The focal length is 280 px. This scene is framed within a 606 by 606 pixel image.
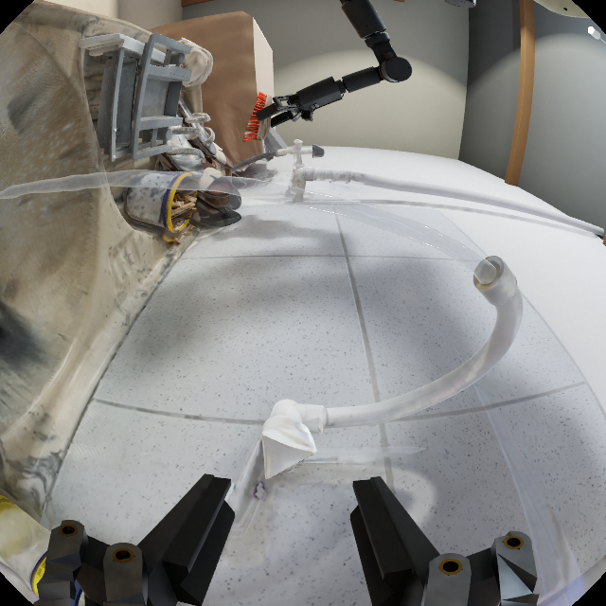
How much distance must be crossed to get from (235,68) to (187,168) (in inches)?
23.20

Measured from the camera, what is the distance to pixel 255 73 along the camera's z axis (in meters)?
0.759

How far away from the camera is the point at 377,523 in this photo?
2.66 inches

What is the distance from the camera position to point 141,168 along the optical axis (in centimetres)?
51.0

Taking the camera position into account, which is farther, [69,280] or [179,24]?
[179,24]

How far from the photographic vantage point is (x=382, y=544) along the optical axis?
0.185 ft

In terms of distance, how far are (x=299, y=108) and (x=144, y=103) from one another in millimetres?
361

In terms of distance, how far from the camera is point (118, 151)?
319mm

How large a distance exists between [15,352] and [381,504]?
43.3 cm

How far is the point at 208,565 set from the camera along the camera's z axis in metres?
0.059

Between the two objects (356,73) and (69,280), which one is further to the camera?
(356,73)

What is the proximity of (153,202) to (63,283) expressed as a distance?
24.8cm

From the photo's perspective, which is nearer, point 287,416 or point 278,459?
point 278,459

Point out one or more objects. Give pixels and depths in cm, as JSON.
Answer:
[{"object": "silver sandal", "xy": [196, 118], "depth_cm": 56.2}, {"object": "grey drawer insert", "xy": [145, 108], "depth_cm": 35.2}, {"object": "white tap", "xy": [454, 383], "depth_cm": 18.9}, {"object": "wooden scrub brush", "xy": [264, 128], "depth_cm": 60.0}]

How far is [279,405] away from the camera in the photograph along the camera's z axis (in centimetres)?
21.2

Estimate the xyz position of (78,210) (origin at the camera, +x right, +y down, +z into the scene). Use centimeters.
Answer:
(-33.6, -13.8, 30.6)

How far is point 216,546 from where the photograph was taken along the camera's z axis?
0.070m

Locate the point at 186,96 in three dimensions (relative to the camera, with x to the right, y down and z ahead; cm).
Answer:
(-32.3, -57.2, 57.6)
